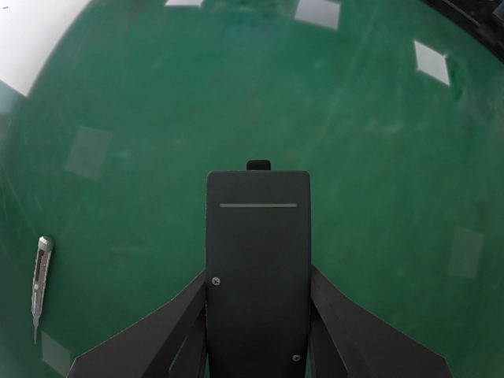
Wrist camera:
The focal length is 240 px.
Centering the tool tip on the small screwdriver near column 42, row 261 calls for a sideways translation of 8 in left.
